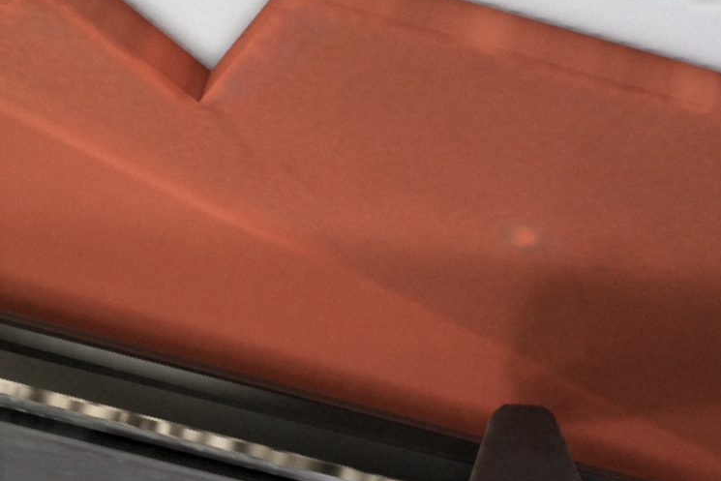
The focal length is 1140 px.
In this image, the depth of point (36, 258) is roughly nine centimetres.
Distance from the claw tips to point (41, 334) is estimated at four centimetres.
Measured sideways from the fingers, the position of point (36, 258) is four centimetres left.
